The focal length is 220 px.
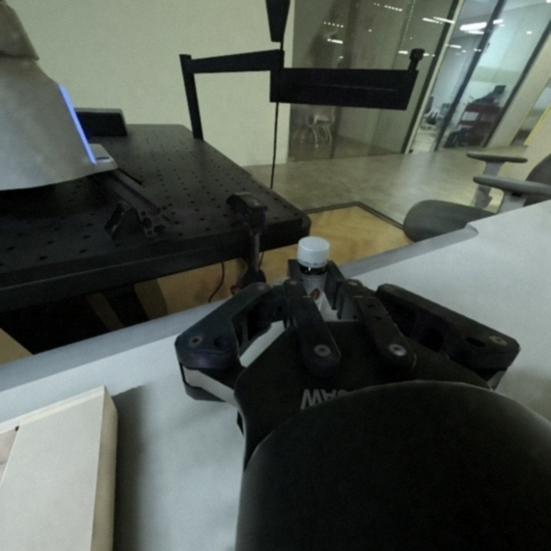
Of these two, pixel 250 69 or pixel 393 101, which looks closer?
pixel 393 101

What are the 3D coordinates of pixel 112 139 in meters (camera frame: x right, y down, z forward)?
(-0.485, -0.405, 0.662)

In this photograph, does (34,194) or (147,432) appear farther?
(34,194)

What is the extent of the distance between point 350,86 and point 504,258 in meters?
0.36

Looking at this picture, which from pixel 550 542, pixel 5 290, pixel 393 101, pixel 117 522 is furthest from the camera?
pixel 393 101

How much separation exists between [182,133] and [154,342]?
0.89m

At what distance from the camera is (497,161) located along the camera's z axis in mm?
1075

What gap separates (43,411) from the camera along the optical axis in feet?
0.38

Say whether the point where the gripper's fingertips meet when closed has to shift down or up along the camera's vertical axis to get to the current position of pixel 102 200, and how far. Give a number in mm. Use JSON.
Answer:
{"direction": "up", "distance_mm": 103}

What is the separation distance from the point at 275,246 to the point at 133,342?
0.641 ft

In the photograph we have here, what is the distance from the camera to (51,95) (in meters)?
0.23

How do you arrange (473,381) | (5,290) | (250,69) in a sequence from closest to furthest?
(473,381) < (5,290) < (250,69)

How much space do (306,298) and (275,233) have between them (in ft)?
0.66

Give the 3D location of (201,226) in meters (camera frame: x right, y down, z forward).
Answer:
(-0.089, -0.058, 0.266)

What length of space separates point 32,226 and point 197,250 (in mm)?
182

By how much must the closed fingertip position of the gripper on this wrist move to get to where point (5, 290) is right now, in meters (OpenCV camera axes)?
(-0.262, 0.016, 0.021)

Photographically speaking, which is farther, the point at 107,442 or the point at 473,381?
the point at 107,442

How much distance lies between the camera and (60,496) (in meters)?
0.09

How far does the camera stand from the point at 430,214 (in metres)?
1.10

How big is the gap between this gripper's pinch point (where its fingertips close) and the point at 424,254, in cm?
20.9

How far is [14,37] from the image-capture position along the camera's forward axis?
20.3 cm

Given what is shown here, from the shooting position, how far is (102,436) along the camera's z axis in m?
0.11

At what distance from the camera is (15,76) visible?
20.8cm

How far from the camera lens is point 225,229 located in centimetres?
26.4

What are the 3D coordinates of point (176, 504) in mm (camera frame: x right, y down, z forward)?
(-49, 113, 110)

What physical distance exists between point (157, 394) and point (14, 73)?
0.32 meters

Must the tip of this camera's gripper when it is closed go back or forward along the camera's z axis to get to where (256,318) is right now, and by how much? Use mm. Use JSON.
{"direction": "back", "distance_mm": 49}
